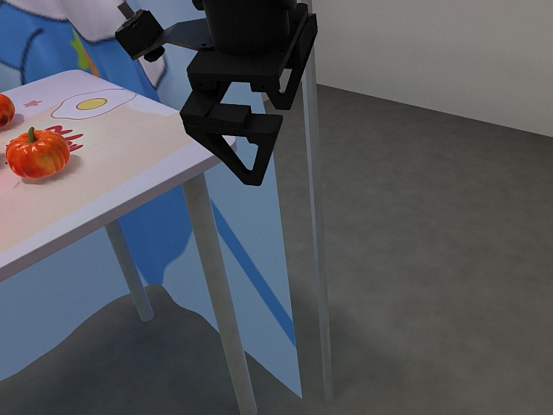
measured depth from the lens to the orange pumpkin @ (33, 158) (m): 0.65
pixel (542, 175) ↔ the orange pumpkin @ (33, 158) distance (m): 1.77
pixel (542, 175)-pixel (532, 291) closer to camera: pixel (532, 291)
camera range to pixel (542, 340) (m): 1.23
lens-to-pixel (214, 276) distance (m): 0.86
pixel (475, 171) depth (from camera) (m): 1.88
